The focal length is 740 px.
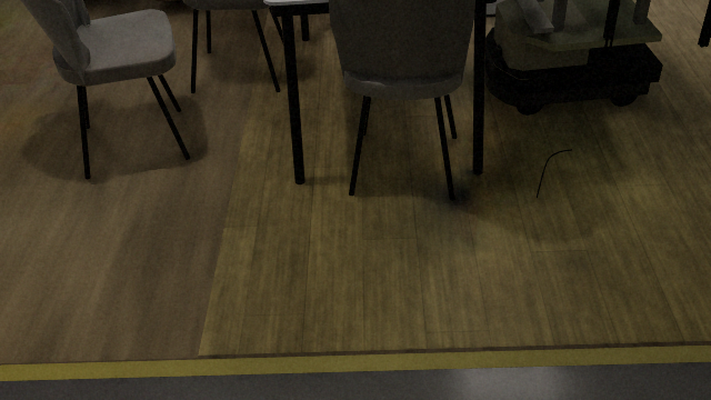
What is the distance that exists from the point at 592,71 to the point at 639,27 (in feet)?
0.808

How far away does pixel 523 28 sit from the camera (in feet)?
9.973

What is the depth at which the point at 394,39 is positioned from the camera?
7.677 ft

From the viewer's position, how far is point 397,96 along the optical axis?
2.512 meters

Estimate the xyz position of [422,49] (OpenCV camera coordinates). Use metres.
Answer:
(0.216, -0.484, 2.392)

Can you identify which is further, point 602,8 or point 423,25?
point 602,8

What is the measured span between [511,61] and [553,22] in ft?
0.745

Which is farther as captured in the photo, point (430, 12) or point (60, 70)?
point (60, 70)

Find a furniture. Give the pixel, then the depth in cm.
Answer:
[411,36], 233.1 cm

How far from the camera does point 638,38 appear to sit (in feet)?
9.645

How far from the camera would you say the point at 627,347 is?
2213 mm

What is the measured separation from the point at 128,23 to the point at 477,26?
1.376 metres

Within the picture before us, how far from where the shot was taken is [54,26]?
8.360ft

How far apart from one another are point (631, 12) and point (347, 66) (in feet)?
4.381

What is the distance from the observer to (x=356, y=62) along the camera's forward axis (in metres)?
2.517

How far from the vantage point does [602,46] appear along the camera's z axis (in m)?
2.946

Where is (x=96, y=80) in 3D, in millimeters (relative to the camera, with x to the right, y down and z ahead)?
(-943, -434, 2704)

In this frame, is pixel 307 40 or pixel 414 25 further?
pixel 307 40
